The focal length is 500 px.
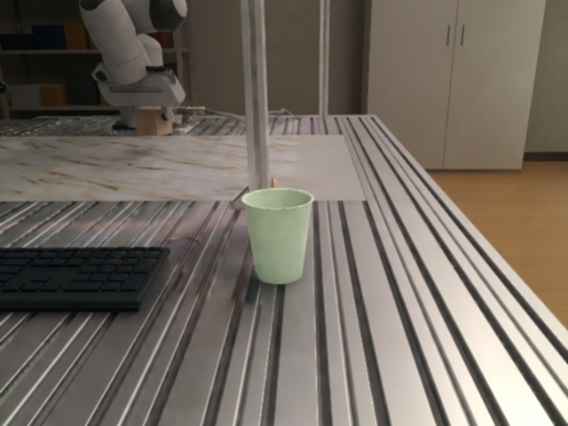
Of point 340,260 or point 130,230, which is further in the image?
point 130,230

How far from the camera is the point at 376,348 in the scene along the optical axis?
17.05 inches

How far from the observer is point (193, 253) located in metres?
0.631

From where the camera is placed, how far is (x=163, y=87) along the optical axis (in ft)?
3.523

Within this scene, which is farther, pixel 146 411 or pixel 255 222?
pixel 255 222

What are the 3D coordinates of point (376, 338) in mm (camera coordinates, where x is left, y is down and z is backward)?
(-82, 111, -447)

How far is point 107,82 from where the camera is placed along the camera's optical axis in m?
1.109

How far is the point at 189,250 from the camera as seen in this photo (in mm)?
666

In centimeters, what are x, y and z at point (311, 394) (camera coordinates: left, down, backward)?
(-2.0, 13.6, -37.8)

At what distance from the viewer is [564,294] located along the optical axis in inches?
81.69

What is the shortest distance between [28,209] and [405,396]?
0.670 metres

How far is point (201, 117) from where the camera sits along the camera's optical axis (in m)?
1.754

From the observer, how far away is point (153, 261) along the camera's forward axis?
0.560 m

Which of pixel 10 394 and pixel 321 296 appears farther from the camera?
pixel 321 296

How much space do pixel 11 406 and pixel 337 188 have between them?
2.075 feet

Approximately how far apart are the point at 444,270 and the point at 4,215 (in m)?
0.659

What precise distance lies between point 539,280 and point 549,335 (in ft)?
6.357
